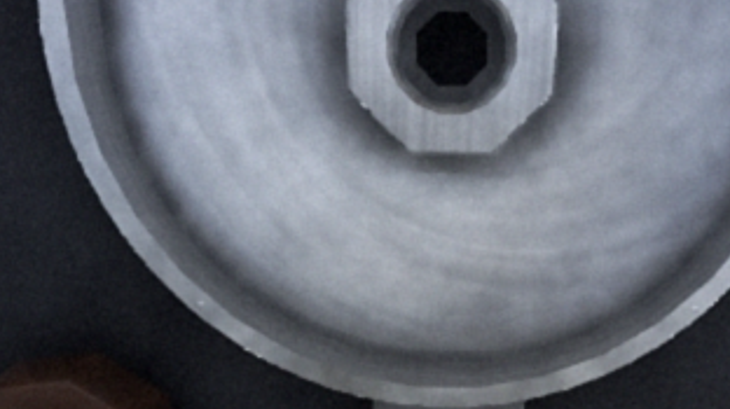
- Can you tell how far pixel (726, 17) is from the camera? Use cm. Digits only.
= 10.4
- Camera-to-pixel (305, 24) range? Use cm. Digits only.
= 11.8
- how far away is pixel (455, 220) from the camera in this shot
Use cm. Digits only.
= 12.0
